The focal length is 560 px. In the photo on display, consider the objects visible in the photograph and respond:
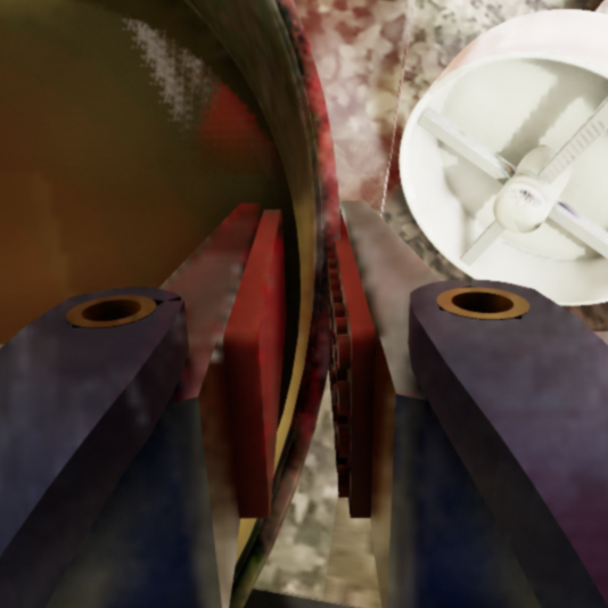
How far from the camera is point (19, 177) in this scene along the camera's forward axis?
11.7 centimetres

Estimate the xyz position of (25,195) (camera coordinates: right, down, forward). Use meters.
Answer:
(-0.058, -0.022, 0.117)

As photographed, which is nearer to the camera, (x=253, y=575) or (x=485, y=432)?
(x=485, y=432)

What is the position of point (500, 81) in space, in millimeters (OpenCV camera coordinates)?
(83, -93, 241)

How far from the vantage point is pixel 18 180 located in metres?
0.12

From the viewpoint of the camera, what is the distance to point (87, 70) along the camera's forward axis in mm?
121

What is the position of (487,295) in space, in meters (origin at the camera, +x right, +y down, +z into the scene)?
(0.013, -0.001, 0.040)

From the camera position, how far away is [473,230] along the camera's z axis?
298 millimetres

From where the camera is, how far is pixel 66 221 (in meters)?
0.12

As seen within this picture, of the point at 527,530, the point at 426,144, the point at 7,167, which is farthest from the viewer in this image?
the point at 426,144

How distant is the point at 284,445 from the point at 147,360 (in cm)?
4.4

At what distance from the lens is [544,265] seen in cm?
28.6

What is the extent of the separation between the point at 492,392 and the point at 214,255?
0.05 m

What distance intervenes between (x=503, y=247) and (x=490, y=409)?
289 mm

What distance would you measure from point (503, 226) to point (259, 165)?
0.504ft

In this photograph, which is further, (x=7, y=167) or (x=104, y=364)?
(x=7, y=167)

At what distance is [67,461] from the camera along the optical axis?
0.02 metres

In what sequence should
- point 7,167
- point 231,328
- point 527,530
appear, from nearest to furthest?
point 527,530 → point 231,328 → point 7,167

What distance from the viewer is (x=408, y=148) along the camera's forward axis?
26.1 cm

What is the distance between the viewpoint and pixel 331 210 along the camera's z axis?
0.252 ft

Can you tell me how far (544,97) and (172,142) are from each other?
7.06 inches

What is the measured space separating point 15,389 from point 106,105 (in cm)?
10.6
